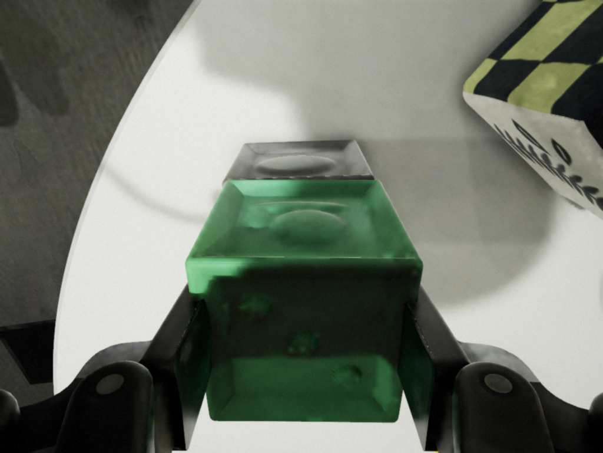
please estimate depth for the green cube @ (276, 356)
Answer in cm.
=> about 10.2 centimeters
Tell me which of the point at (88, 204) and the point at (103, 148) is more distant from the lens.
=> the point at (103, 148)
Would you say the point at (96, 120) sits under 200 centimeters away from the camera?
=> yes
Estimate the distance between the camera and the point at (353, 278). Answer in cm.
=> about 8.9 centimeters
